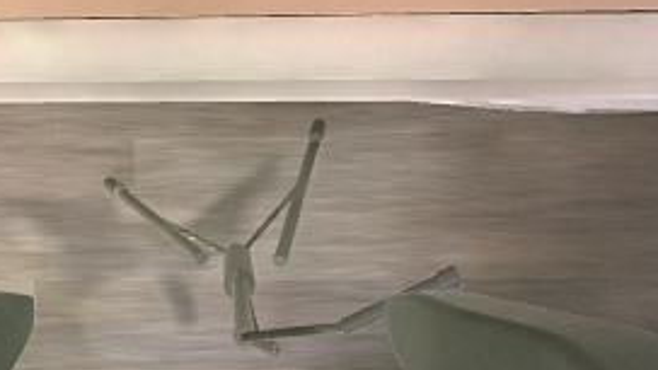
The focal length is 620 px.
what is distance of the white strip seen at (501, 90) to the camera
0.179 m.
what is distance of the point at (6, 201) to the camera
0.949 m.
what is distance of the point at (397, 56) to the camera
0.168 m.
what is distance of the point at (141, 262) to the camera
1.004 m.
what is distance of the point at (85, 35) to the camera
0.149 m.
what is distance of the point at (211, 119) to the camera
0.992 m.
